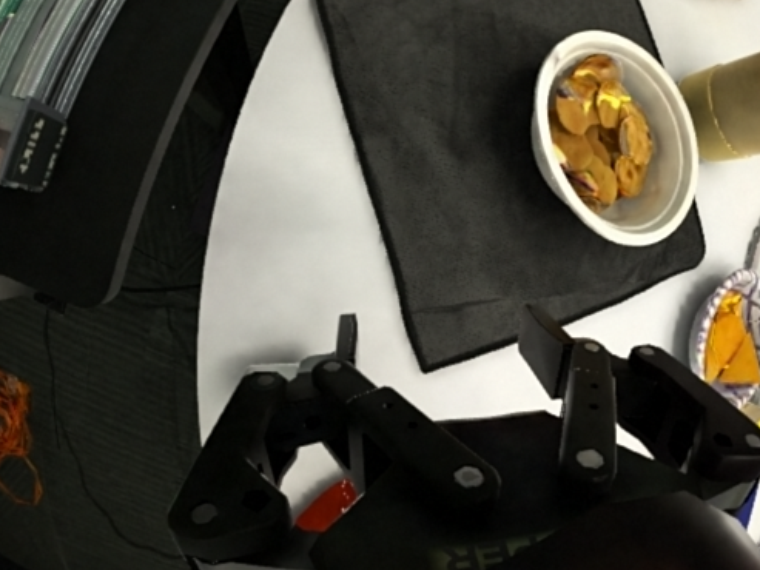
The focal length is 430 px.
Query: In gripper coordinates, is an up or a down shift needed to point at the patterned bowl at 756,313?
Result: down
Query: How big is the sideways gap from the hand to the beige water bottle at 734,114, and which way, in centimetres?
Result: right: 29
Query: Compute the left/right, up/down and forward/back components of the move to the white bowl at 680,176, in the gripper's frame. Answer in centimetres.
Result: right: 22, then up: 6, then forward: 12
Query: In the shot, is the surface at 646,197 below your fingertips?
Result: no
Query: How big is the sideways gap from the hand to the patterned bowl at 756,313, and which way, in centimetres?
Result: right: 40
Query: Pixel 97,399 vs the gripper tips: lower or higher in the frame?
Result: lower
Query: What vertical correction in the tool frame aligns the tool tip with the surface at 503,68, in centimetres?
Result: up: 13
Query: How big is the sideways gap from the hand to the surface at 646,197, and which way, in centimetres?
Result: right: 20
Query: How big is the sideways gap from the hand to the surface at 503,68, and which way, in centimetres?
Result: right: 8
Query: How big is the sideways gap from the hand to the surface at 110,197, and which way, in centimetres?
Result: left: 15
